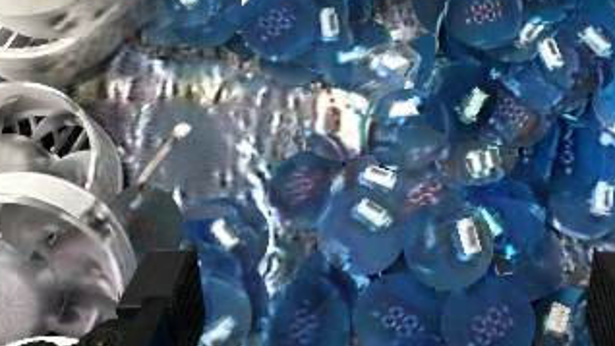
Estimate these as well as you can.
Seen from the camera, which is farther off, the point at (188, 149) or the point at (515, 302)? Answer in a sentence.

Measured from the camera, the farther of the point at (188, 149) and the point at (515, 302) is the point at (188, 149).

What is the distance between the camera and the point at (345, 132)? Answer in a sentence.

The photo places the point at (345, 132) at a depth of 28.8 cm.

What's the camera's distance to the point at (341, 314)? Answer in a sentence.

The camera sees the point at (341, 314) at a depth of 26.7 cm.

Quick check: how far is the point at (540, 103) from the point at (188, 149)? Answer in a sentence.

The 3D distance between the point at (540, 103) and the point at (188, 149) comes to 14.3 cm.

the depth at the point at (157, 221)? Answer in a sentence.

The z-distance from the camera to the point at (157, 221) is 26.8 cm.

